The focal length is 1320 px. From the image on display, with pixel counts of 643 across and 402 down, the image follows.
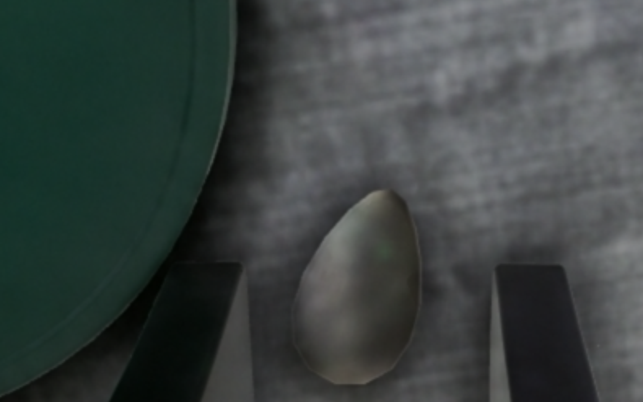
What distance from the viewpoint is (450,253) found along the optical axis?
13.4 cm

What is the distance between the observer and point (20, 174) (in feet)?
0.415

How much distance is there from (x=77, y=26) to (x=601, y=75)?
49 millimetres

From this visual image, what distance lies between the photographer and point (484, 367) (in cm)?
13.8

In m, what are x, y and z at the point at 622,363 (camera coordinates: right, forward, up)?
(0.032, 0.137, -0.017)

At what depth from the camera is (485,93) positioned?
0.127m

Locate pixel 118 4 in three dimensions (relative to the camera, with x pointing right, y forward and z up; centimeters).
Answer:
(-1.8, 12.0, 1.7)

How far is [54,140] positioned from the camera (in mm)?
125

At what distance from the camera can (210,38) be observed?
0.393 feet

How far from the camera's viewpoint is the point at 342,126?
12.9 cm

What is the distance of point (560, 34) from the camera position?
0.125 meters

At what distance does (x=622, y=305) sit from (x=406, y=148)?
2.8 centimetres

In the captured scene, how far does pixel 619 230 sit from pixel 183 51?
0.047m

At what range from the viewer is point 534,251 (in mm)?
133

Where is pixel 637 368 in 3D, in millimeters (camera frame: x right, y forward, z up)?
(33, 137, -18)

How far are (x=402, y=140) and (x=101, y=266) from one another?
0.031 metres
